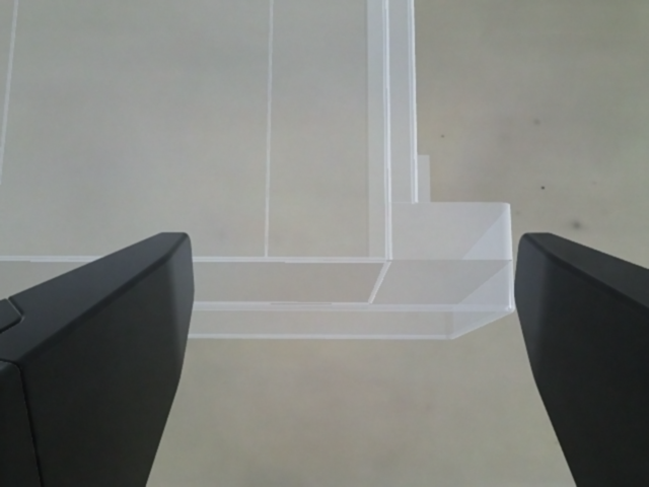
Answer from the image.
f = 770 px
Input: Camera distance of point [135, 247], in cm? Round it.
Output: 10 cm or so.
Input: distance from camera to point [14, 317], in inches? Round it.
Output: Approximately 3 in.
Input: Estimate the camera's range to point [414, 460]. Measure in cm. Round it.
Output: About 34 cm.
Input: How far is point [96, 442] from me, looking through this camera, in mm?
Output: Roughly 77 mm.
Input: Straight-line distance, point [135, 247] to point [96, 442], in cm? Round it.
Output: Close to 3 cm.
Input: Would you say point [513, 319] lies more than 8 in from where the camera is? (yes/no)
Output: Yes.
